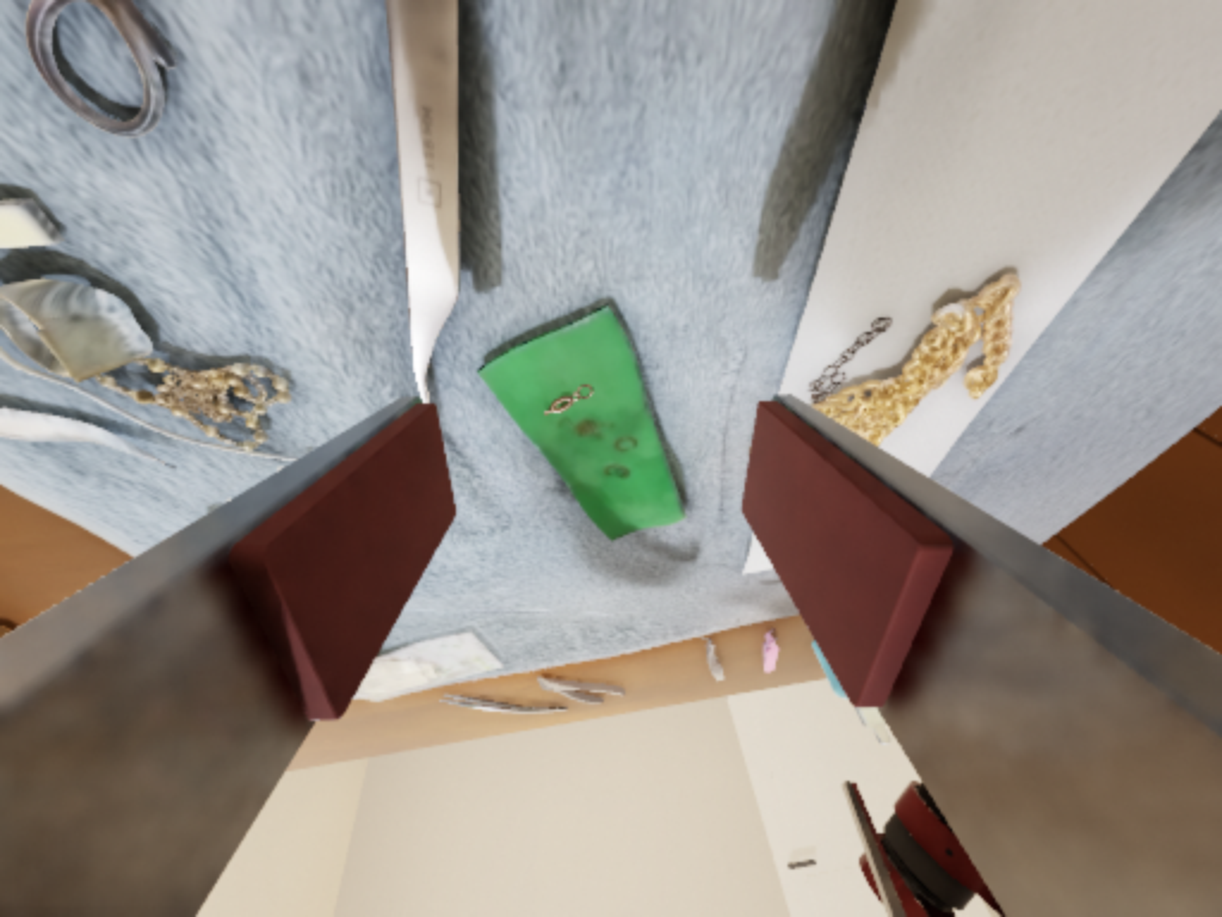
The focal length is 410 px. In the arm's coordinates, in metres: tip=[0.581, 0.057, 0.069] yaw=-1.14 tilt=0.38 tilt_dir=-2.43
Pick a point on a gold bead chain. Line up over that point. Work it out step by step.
Gold bead chain: at (204, 399)
Where the gripper would land: (581, 347)
Error right in the image ≈ -0.092 m
Error up in the image ≈ -0.007 m
Image right, in the arm's axes = (cos(yaw), sin(yaw)) = (cos(-1.14), sin(-1.14)) = (0.418, -0.909)
Image up, in the arm's axes = (-sin(yaw), cos(yaw)) = (0.909, 0.418)
Move = error right × image right + error up × image up = -0.092 × (0.418, -0.909) + (-0.007) × (0.909, 0.418) = (-0.045, 0.081) m
New position = tip + move = (0.581, 0.057) + (-0.045, 0.081) = (0.536, 0.138) m
Distance to move = √((-0.045)² + 0.081²) = 0.093 m
Lined up to begin with (within 0.02 m)? 0.093 ≥ 0.02, so no
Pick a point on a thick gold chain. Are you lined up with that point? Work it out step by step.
Thick gold chain: at (932, 366)
Where the gripper would land: (581, 347)
Error right in the image ≈ 0.097 m
Error up in the image ≈ -0.007 m
Image right, in the arm's axes = (cos(yaw), sin(yaw)) = (cos(-1.14), sin(-1.14)) = (0.418, -0.909)
Image up, in the arm's axes = (-sin(yaw), cos(yaw)) = (0.909, 0.418)
Move = error right × image right + error up × image up = 0.097 × (0.418, -0.909) + (-0.007) × (0.909, 0.418) = (0.034, -0.091) m
New position = tip + move = (0.581, 0.057) + (0.034, -0.091) = (0.615, -0.034) m
Distance to move = √(0.034² + (-0.091)²) = 0.097 m
Lined up (within 0.02 m)? 0.097 ≥ 0.02, so no
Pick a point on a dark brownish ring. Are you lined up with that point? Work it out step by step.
Dark brownish ring: at (41, 15)
Where the gripper would land: (581, 347)
Error right in the image ≈ -0.071 m
Error up in the image ≈ 0.057 m
Image right, in the arm's axes = (cos(yaw), sin(yaw)) = (cos(-1.14), sin(-1.14)) = (0.418, -0.909)
Image up, in the arm's axes = (-sin(yaw), cos(yaw)) = (0.909, 0.418)
Move = error right × image right + error up × image up = -0.071 × (0.418, -0.909) + 0.057 × (0.909, 0.418) = (0.022, 0.088) m
New position = tip + move = (0.581, 0.057) + (0.022, 0.088) = (0.603, 0.145) m
Distance to move = √(0.022² + 0.088²) = 0.091 m
Lined up (within 0.02 m)? 0.091 ≥ 0.02, so no
